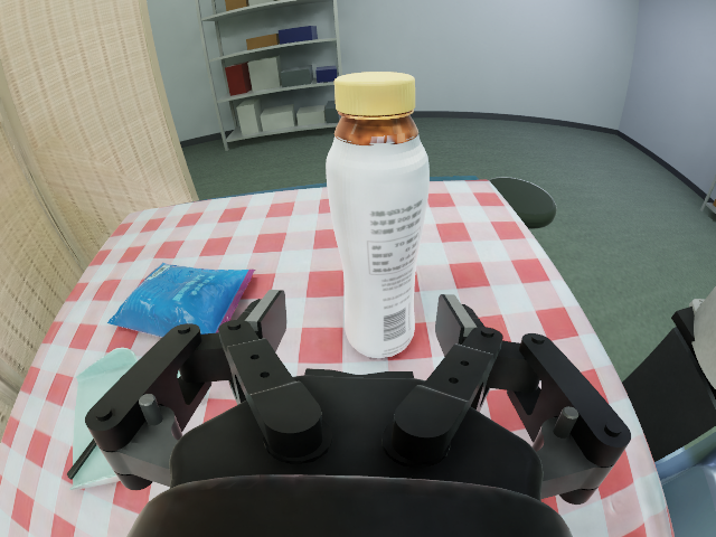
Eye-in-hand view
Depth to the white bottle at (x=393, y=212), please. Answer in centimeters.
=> 16.7 cm
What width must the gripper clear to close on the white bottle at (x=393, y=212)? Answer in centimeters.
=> 5.5 cm
